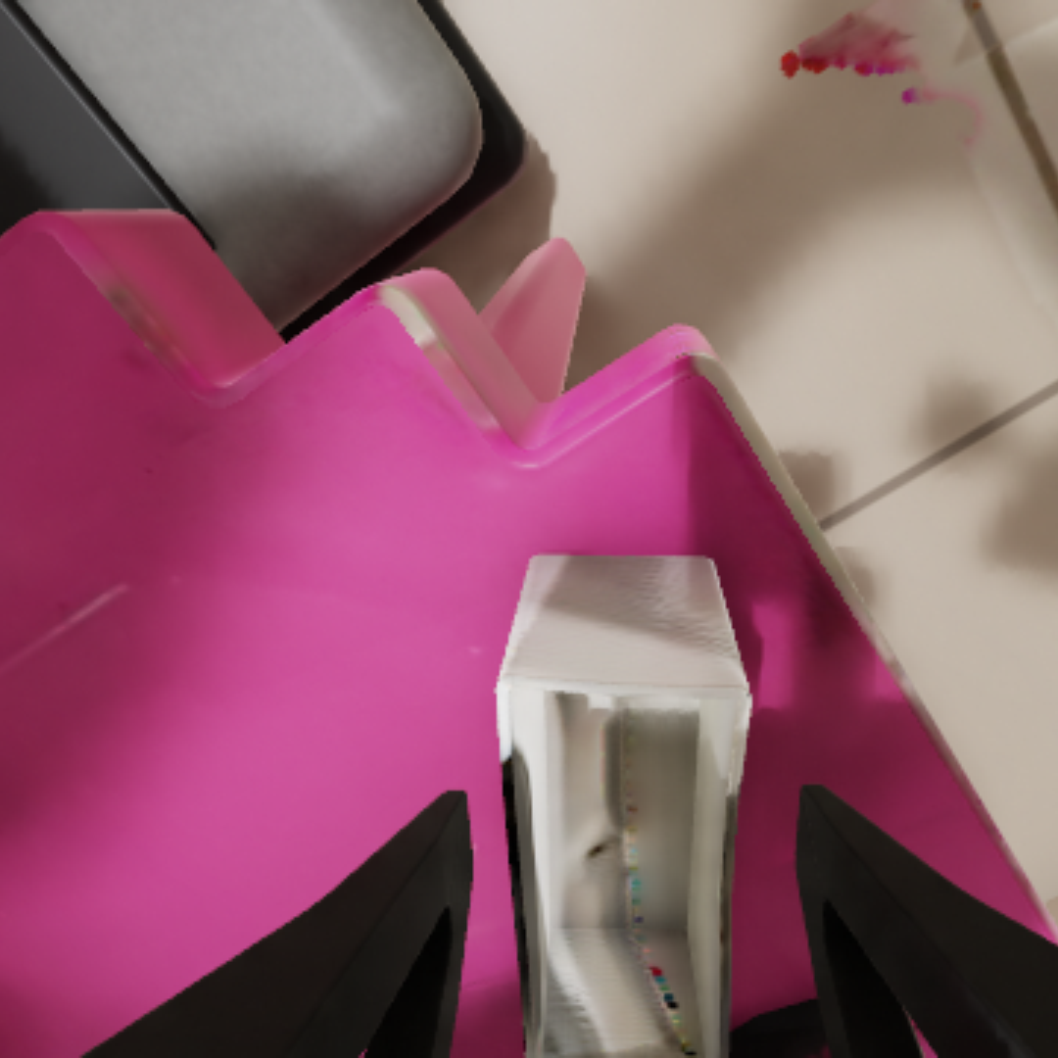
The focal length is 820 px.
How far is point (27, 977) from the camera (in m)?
0.18
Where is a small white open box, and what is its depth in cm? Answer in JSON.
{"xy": [606, 797], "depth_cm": 15.8}
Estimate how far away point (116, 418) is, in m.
0.13
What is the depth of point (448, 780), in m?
0.16
